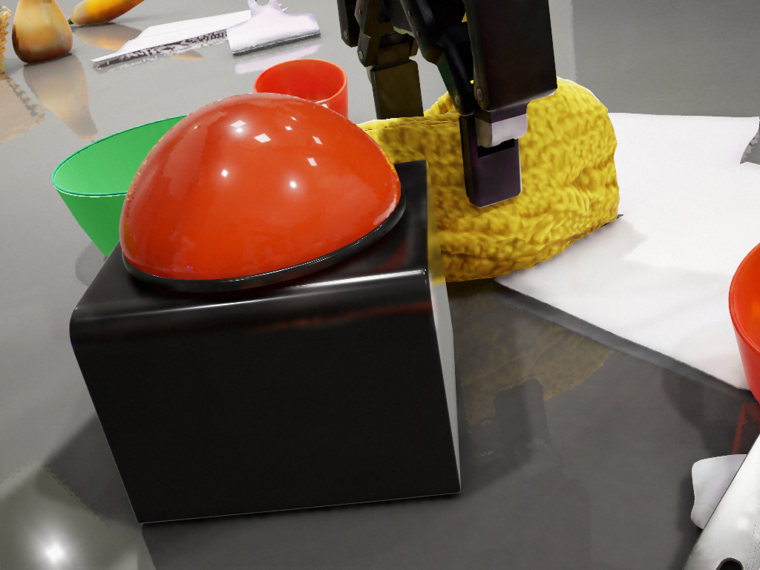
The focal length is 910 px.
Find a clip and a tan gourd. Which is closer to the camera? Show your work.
Clip: pixel (268, 25), depth: about 89.0 cm
Tan gourd: pixel (44, 21), depth: about 99.7 cm
Depths: 89.0 < 99.7
Closer to the camera: clip
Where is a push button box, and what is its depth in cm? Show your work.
Pixel: (260, 361)
Edge pixels: (237, 95), (278, 510)
Apparent span = sqrt((278 - 237)^2 + (510 - 95)^2) = 417 px
True span: about 12.6 cm
Distance = focal length * true span / apparent span = 910 * 12.6 / 417 = 27.5 cm
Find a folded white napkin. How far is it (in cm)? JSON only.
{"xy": [154, 39], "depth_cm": 99.1}
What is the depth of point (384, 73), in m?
0.42
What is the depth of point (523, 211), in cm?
36.6
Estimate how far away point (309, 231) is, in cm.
24.9
